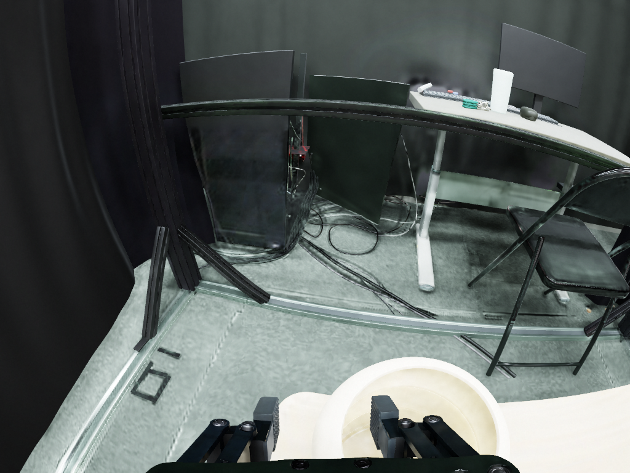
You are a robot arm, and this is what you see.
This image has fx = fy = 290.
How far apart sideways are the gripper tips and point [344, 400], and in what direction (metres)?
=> 0.009 m right.
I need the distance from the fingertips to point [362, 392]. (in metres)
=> About 0.053 m.
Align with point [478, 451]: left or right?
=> Right.
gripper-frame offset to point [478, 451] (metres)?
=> 0.088 m right, 0.042 m down, 0.013 m forward.
